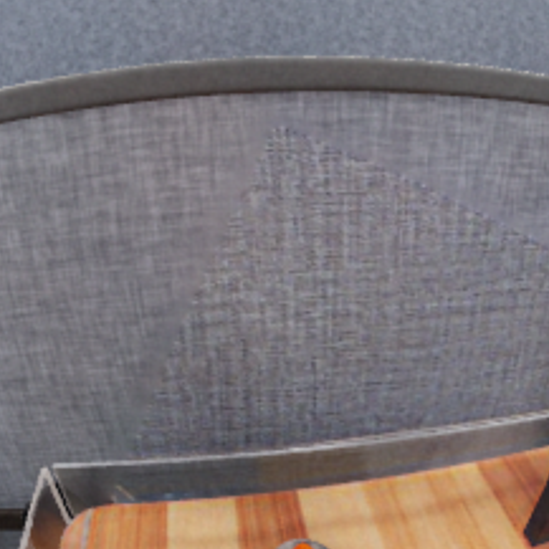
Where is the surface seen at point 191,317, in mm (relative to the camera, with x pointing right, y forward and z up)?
(-36, 216, -18)

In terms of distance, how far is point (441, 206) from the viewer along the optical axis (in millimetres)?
210

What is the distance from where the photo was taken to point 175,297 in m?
0.212

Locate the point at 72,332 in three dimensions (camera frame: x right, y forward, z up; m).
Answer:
(-0.089, 0.212, -0.024)

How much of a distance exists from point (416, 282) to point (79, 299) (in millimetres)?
147

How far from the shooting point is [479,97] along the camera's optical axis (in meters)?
0.192

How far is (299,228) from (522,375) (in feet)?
0.497

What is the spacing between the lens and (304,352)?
230 millimetres

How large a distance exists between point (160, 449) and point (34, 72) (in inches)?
7.68

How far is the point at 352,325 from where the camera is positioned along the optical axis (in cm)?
22.7

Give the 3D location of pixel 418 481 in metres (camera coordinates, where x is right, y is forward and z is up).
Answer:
(0.069, 0.223, -0.099)

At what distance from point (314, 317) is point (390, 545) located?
10.5 centimetres

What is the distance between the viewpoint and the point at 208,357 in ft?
0.737

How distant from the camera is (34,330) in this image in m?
0.209

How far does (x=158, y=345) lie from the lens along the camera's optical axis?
0.219 meters

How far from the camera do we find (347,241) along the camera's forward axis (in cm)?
21.2

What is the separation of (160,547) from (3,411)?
0.103 meters

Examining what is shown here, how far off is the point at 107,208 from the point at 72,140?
3.1 centimetres
